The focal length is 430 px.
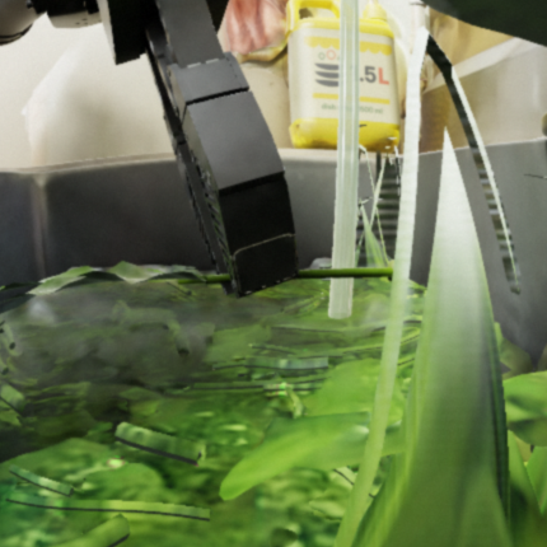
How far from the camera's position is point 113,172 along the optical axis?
47.1cm

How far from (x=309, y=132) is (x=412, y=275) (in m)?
0.218

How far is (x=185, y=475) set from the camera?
0.122m

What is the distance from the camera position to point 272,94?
1.898ft

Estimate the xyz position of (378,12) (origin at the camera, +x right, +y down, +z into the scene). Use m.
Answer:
(0.144, -0.368, 0.520)

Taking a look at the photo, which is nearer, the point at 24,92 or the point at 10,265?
the point at 10,265

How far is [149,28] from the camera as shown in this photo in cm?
16.3

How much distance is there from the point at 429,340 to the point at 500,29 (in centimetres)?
8.0

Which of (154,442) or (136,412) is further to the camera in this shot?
(136,412)

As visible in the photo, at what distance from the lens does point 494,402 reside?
7.2 centimetres

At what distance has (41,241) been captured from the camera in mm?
467

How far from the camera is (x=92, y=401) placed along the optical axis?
16.9cm

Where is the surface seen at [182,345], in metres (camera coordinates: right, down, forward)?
(-0.046, 0.036, 0.213)

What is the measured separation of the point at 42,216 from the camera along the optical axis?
0.468m

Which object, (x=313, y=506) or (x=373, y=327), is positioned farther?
(x=373, y=327)

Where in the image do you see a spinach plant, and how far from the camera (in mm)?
[118, 271], 171 mm

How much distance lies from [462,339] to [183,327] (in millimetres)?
188

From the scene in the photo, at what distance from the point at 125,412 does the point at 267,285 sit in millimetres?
82
